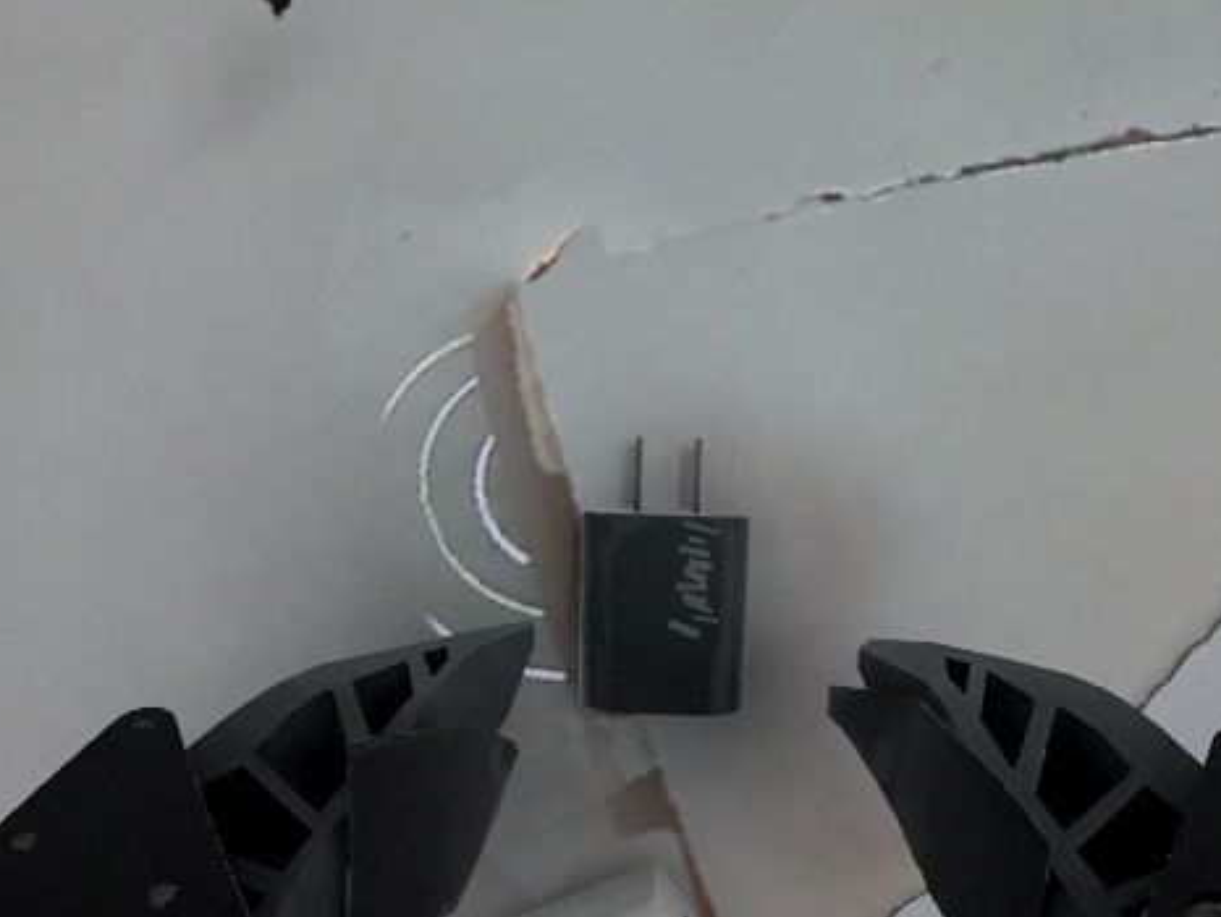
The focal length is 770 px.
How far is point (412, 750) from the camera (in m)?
0.068
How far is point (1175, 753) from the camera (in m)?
0.066
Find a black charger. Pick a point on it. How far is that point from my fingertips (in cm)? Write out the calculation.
Where the fingertips would meet: at (690, 681), depth ≈ 11.7 cm
Black charger: at (643, 661), depth ≈ 15.4 cm
Ahead = object depth - fingertip depth = 15.4 - 11.7 = 3.7 cm
Right of the fingertips ≈ -1.1 cm
Down from the fingertips ≈ 0.8 cm
Total distance = √(ahead² + right² + down²) = √(3.7² + (-1.1)² + 0.8²) = 3.9 cm
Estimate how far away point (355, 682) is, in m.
0.082
